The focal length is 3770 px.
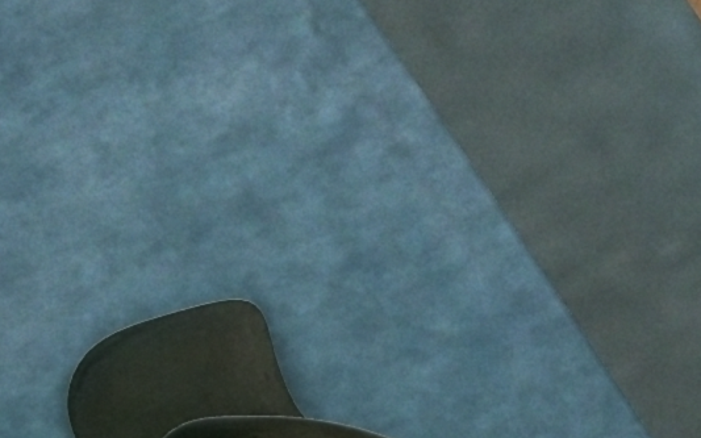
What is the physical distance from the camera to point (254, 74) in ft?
6.984

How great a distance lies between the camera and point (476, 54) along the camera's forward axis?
289.8 cm

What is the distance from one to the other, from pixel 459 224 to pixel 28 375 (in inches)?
10.02

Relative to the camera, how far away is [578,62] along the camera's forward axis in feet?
9.508

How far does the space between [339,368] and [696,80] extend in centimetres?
88.0

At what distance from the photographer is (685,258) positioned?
2856 mm

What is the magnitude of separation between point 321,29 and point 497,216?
14.8 centimetres

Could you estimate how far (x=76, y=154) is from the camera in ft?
6.930

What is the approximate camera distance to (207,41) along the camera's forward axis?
213.3 centimetres

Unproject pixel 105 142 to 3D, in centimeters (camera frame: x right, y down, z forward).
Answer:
(-13.7, -4.3, 211.5)

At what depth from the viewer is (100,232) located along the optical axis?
6.889 ft

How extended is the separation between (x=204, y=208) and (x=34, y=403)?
0.145 m

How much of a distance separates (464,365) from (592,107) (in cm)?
83.0

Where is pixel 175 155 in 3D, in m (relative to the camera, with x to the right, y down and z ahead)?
(-0.098, -0.035, 2.114)

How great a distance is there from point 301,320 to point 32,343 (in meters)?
0.149

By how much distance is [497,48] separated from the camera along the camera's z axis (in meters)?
2.900

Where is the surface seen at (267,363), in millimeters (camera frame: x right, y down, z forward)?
(-45, 79, 2053)

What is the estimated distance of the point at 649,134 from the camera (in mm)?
2883
